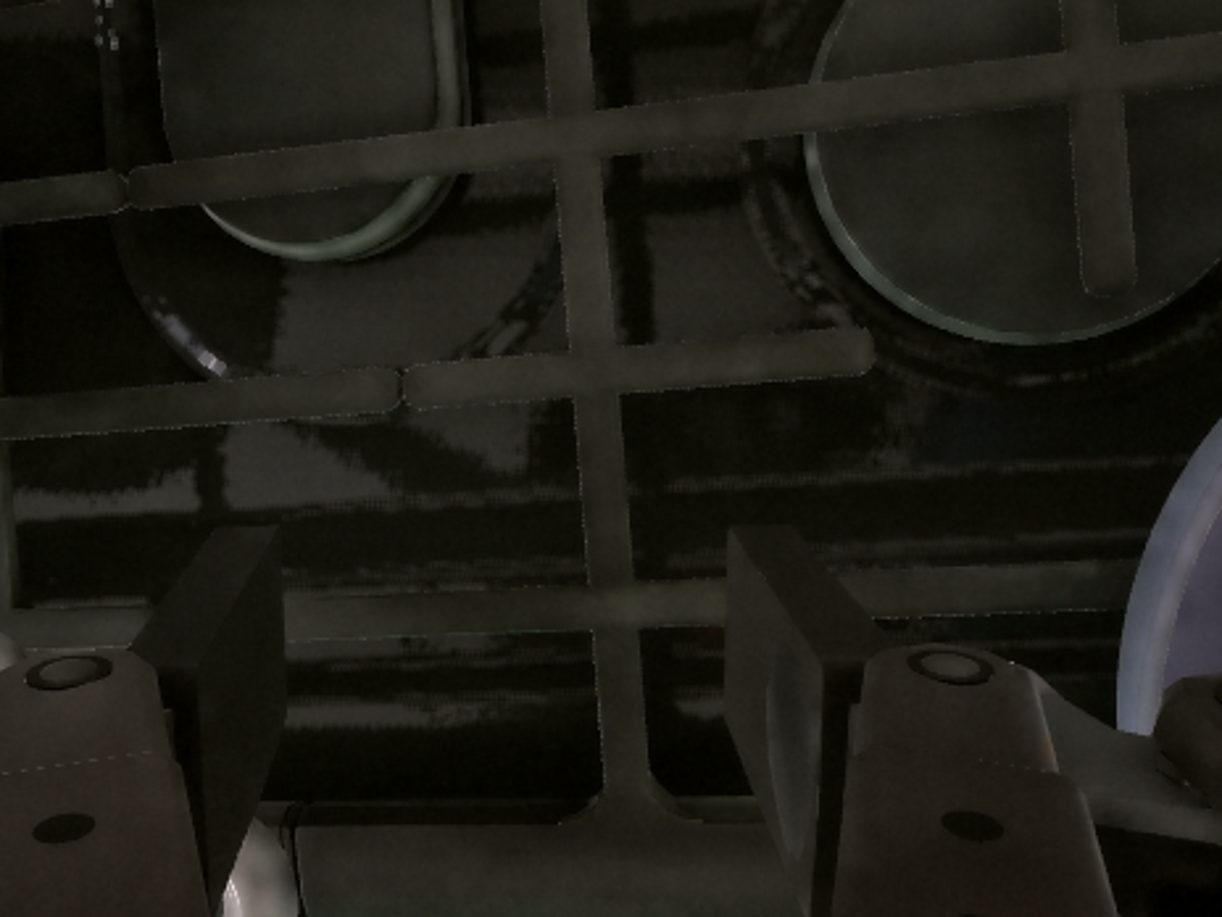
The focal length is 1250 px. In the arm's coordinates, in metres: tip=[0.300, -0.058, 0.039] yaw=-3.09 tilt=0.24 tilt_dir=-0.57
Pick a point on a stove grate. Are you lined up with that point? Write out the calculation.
Stove grate: at (599, 841)
Going straight down, the gripper lands at: (625, 483)
Gap right in the picture ≈ -0.006 m
Gap up in the picture ≈ -0.078 m
Picture right, in the arm's axes = (cos(yaw), sin(yaw)) = (cos(-3.09), sin(-3.09)) = (-0.999, -0.052)
Picture up, in the arm's axes = (-sin(yaw), cos(yaw)) = (0.052, -0.999)
Move = gap right × picture right + gap up × picture up = -0.006 × (-0.999, -0.052) + (-0.078) × (0.052, -0.999) = (0.002, 0.078) m
Target = tip + move = (0.300, -0.058) + (0.002, 0.078) = (0.302, 0.020) m
Length of the move = √(0.002² + 0.078²) = 0.078 m
Lined up (within 0.02 m)? 0.078 ≥ 0.02, so no
